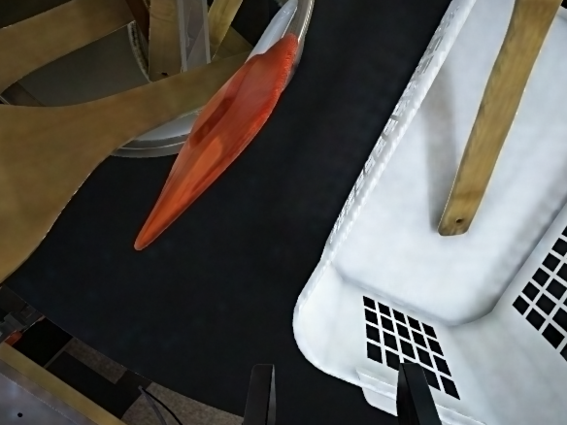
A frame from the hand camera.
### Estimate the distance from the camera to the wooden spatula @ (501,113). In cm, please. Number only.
23.7

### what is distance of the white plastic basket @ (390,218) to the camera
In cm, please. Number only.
33.0

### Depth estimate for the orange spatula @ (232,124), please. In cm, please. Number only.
9.5

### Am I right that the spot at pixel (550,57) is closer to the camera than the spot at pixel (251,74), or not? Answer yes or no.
No

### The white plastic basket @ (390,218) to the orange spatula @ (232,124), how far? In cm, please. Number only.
25.8

